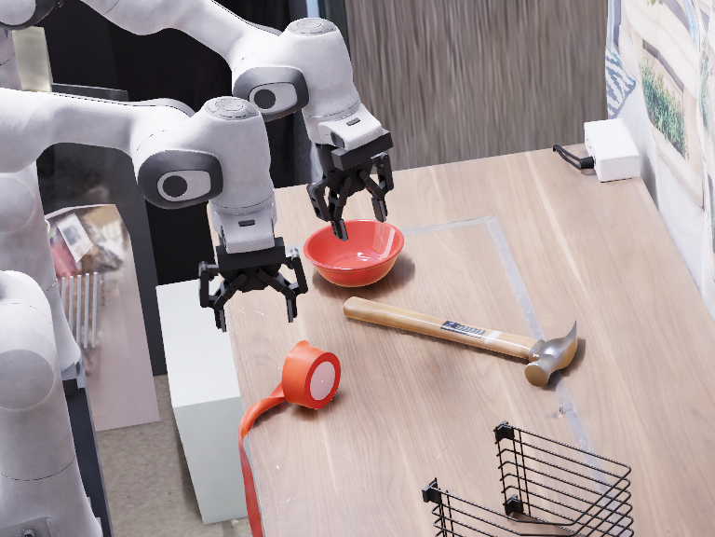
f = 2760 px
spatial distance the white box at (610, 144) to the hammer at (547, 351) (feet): 2
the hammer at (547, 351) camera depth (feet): 14
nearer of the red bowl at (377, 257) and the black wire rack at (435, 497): black wire rack
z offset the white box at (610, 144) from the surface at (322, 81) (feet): 2
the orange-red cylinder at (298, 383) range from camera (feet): 13
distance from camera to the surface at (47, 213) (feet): 19
